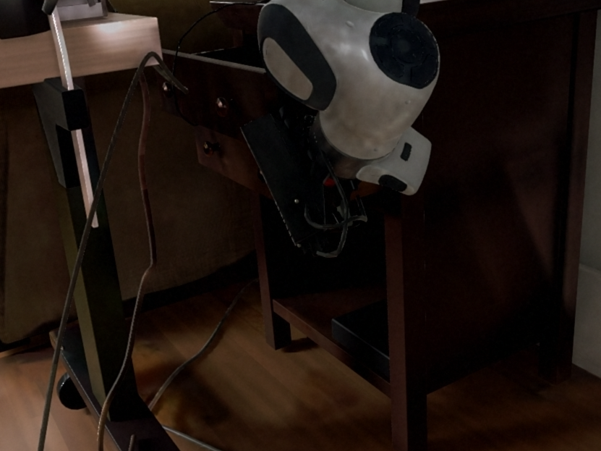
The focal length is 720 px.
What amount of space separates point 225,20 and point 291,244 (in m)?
0.450

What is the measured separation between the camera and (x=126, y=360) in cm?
89.1

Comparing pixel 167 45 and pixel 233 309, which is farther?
pixel 233 309

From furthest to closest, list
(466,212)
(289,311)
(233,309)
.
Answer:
(233,309) > (289,311) > (466,212)

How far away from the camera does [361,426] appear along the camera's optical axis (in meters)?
1.234

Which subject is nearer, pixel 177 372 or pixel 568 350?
pixel 568 350

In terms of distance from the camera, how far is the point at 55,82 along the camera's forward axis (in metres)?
0.644

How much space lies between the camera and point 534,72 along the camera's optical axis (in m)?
1.057

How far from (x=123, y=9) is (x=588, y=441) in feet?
3.726

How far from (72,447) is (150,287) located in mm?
471

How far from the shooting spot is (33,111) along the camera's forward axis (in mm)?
1390

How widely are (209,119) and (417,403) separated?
0.529 metres

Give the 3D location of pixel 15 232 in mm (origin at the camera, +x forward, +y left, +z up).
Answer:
(1426, 572, -13)

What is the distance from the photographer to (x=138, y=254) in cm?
159.5

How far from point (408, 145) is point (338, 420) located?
0.648 metres

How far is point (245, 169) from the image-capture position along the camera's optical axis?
1.098 metres

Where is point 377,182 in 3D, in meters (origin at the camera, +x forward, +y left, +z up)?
(0.767, -0.081, 0.046)

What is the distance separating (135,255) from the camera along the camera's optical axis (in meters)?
1.592

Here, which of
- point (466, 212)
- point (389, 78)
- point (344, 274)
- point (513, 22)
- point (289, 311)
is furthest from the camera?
point (344, 274)

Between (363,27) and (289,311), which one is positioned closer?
(363,27)

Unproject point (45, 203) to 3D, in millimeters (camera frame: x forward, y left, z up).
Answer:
(1446, 518, 44)

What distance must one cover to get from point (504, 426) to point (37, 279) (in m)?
0.949

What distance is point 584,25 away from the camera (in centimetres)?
107.1
